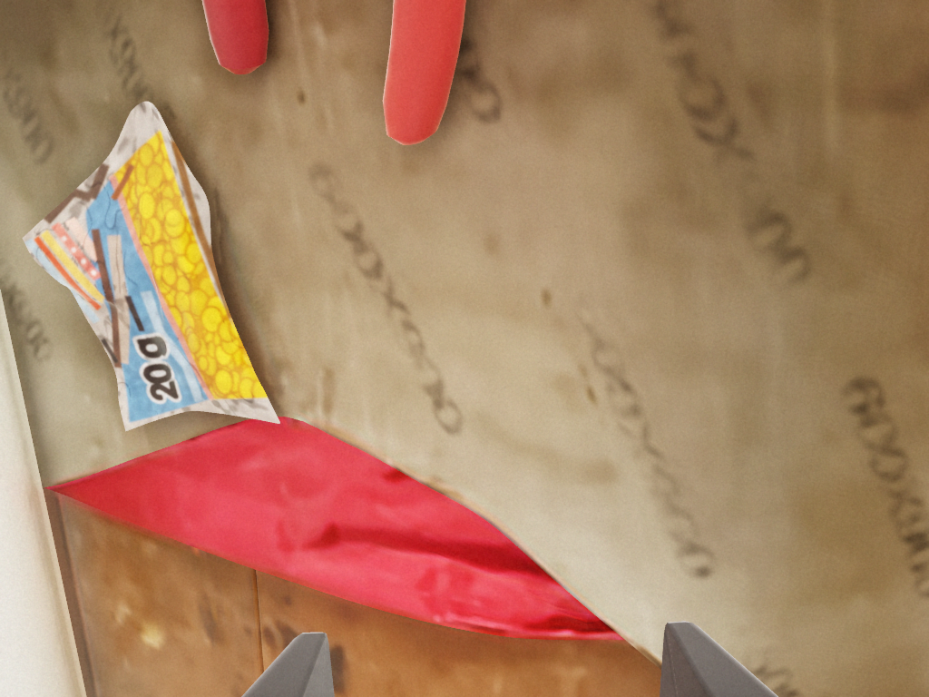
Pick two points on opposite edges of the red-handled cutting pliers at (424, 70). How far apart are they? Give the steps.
Actual size ≈ 1.4 cm
Endpoints: (387, 67), (453, 74)
Apparent size = √((453 − 387)² + (74 − 67)²) = 66 px
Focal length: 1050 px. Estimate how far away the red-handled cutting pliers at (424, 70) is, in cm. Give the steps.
Depth = focal length × actual size ÷ apparent size = 1050 × 1.4 ÷ 66 = 22.3 cm
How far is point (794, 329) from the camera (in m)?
0.219
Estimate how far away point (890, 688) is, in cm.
28.6
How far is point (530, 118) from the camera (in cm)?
22.2
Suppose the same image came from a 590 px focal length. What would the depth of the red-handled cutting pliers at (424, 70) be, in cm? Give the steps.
Depth = focal length × actual size ÷ apparent size = 590 × 1.4 ÷ 66 = 12.5 cm
